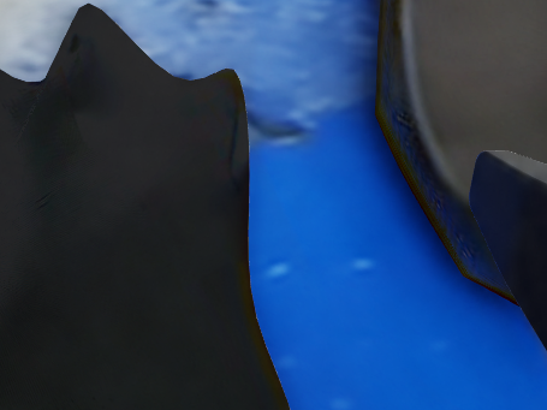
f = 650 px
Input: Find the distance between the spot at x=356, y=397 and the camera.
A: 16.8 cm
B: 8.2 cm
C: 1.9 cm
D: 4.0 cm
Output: A
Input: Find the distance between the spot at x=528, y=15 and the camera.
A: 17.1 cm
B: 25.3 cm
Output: A
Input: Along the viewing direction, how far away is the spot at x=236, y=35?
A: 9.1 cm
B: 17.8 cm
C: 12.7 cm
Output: B
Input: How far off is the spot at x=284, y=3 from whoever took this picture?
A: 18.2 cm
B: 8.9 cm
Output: A
